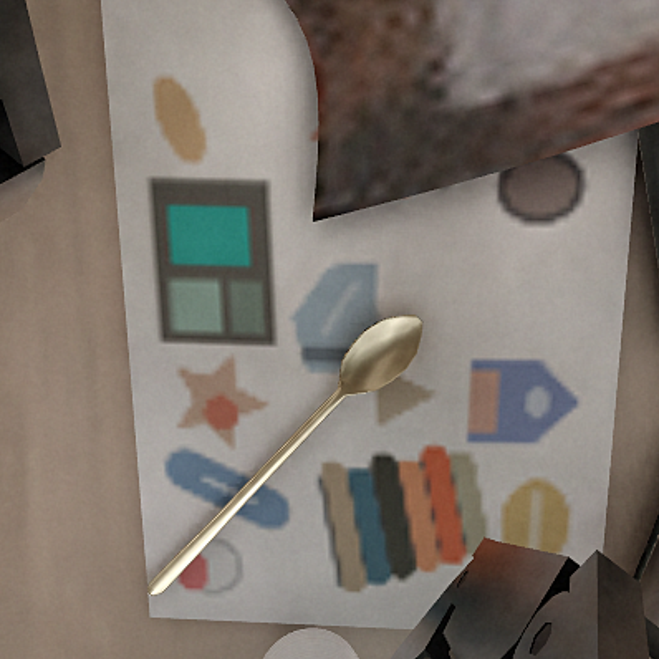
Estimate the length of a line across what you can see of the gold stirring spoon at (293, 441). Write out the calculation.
Real size ≈ 13.7 cm
Edge pixels: (147, 587), (417, 318)
Apparent size = sqrt((417 - 147)^2 + (587 - 318)^2) = 381 px
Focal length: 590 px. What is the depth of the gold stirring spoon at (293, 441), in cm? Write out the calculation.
Depth = focal length * real size / apparent size = 590 * 13.7 / 381 = 21.2 cm
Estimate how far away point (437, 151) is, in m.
0.169
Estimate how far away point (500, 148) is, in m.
0.164
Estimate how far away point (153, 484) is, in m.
0.211
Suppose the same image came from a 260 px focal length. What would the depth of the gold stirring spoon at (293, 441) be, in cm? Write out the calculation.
Depth = focal length * real size / apparent size = 260 * 13.7 / 381 = 9.3 cm
